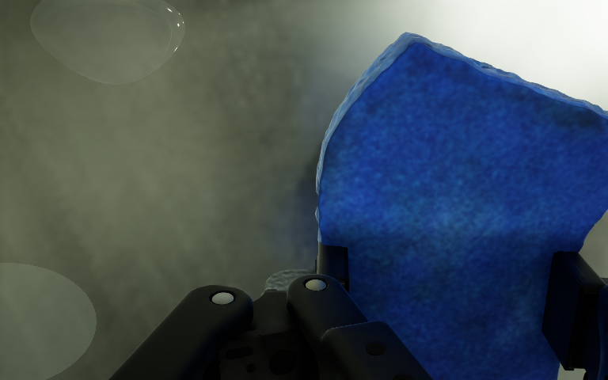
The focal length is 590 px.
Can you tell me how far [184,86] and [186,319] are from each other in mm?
108

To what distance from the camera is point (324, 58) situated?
0.638 feet

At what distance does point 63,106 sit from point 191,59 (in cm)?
4.8

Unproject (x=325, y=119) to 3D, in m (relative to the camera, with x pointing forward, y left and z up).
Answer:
(0.201, -0.007, 0.024)

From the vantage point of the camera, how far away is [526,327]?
0.496 feet

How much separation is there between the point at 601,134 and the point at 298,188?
104 millimetres

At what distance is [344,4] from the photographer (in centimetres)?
18.8

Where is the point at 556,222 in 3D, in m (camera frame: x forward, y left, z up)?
(0.142, -0.060, -0.008)

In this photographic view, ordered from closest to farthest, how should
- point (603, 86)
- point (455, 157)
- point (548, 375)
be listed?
point (455, 157)
point (548, 375)
point (603, 86)

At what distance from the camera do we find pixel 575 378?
0.226m

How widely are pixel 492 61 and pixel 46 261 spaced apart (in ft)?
0.576

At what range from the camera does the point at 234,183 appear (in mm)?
210

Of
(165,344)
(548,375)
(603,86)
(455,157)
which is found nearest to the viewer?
(165,344)

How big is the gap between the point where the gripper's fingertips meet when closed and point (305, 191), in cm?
5.6

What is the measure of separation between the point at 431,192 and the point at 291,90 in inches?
3.01

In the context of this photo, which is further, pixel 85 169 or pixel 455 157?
pixel 85 169

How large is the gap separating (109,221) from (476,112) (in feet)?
0.466

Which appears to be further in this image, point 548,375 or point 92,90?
point 92,90

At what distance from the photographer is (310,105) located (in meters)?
0.200

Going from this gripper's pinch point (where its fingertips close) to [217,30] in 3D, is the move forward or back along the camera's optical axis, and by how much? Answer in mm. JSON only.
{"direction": "forward", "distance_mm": 21}

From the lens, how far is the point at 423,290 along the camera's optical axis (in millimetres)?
147

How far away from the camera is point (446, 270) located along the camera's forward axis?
0.145 meters

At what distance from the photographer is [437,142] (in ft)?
0.442

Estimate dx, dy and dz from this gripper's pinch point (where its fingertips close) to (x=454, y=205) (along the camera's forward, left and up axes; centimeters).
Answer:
(-3.2, 0.2, 1.3)

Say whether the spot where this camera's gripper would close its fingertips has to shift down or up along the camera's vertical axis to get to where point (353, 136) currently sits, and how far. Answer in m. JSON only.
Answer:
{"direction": "up", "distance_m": 0.029}

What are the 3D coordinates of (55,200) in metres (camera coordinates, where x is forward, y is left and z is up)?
(0.215, 0.090, -0.004)

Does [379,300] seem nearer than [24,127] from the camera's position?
Yes
